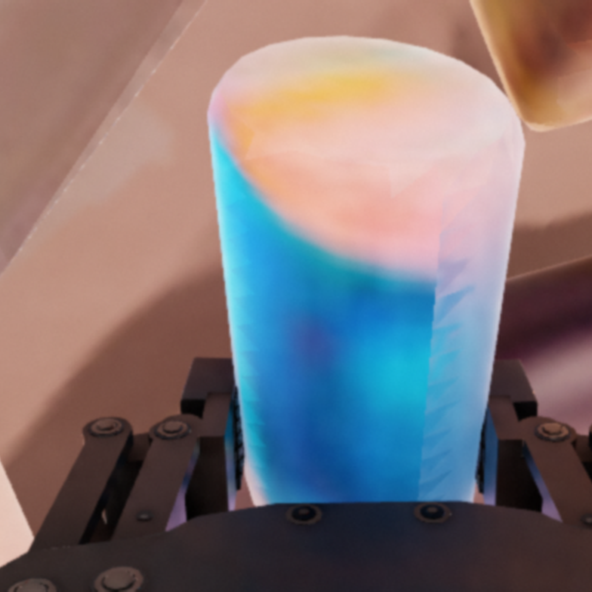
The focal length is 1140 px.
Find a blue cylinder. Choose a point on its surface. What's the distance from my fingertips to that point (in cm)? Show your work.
Where the fingertips would meet: pixel (356, 396), depth ≈ 20.3 cm
Blue cylinder: pixel (370, 278), depth ≈ 14.3 cm
Ahead = object depth - fingertip depth = 14.3 - 20.3 = -6.0 cm
Right of the fingertips ≈ 0.0 cm
Down from the fingertips ≈ -2.0 cm
Straight-line distance = sqrt(ahead^2 + right^2 + down^2) = sqrt((-6.0)^2 + 0.0^2 + (-2.0)^2) = 6.3 cm
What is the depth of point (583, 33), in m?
0.174
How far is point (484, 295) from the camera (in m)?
0.153
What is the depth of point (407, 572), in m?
0.134
